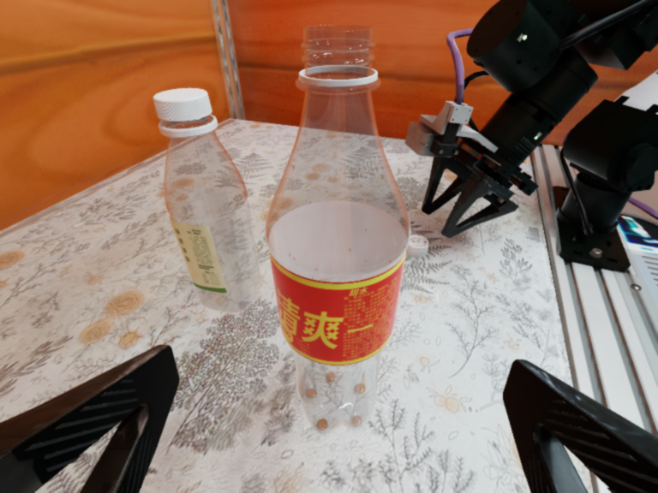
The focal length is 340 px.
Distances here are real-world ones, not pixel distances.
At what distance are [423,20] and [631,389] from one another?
689mm

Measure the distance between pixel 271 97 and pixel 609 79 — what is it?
71.9 centimetres

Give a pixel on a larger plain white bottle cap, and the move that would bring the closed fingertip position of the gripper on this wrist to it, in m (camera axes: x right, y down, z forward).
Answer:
(186, 98), offset (-0.103, -0.137, 0.146)

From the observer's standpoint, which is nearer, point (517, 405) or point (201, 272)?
point (517, 405)

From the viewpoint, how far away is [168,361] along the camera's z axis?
3.51 inches

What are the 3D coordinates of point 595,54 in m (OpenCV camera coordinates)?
(0.247, -0.178, 0.314)

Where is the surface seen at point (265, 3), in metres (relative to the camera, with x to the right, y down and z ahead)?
(-0.144, -0.547, 0.761)

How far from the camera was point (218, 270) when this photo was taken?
0.313m

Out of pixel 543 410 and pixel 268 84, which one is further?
pixel 268 84

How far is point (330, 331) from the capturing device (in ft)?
0.548

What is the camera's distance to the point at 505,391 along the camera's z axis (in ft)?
0.296

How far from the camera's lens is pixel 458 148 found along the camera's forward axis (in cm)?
37.6

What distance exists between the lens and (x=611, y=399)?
27.2 cm

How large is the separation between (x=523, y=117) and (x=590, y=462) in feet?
1.154

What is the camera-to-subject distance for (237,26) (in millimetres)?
813

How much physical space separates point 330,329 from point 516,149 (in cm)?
29.6

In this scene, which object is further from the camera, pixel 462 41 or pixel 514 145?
pixel 462 41

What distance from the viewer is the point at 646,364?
29.7 cm

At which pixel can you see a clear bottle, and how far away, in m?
[343, 246], 0.138 m
